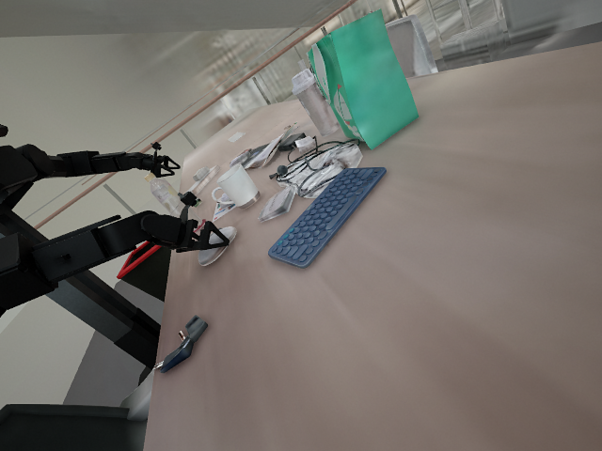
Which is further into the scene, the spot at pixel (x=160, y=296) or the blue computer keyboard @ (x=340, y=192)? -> The spot at pixel (x=160, y=296).
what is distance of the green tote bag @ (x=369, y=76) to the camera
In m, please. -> ~0.665m.
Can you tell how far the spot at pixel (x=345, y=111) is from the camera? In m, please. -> ~0.720m.
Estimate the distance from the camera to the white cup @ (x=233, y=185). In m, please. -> ~0.855m.
